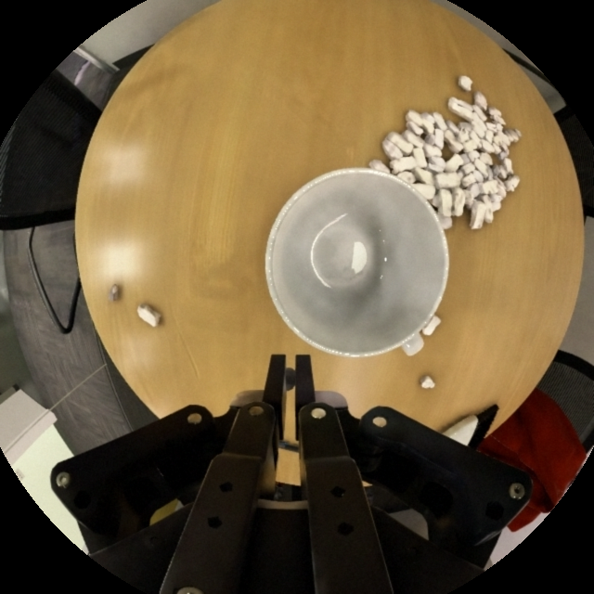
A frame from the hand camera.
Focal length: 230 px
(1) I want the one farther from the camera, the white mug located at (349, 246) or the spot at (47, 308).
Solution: The spot at (47, 308).
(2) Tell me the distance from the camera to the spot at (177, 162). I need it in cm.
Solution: Approximately 19.3 cm.
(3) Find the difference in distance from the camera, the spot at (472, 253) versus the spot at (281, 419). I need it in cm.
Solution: About 13.6 cm.
